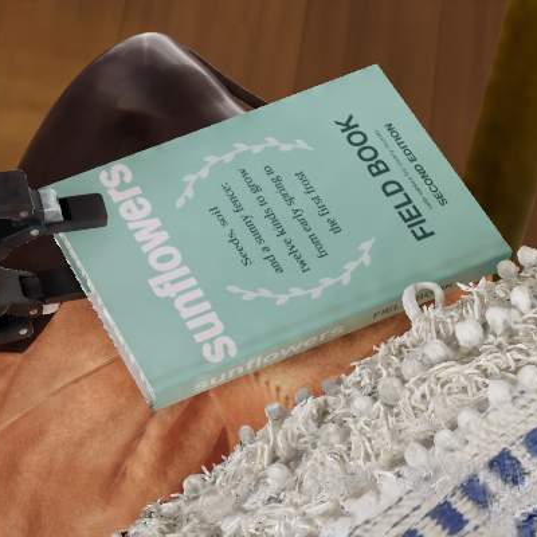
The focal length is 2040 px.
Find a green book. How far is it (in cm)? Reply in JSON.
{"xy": [265, 216], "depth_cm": 123.3}
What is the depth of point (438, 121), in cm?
249.5
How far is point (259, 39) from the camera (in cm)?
256.7
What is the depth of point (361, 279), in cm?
121.0
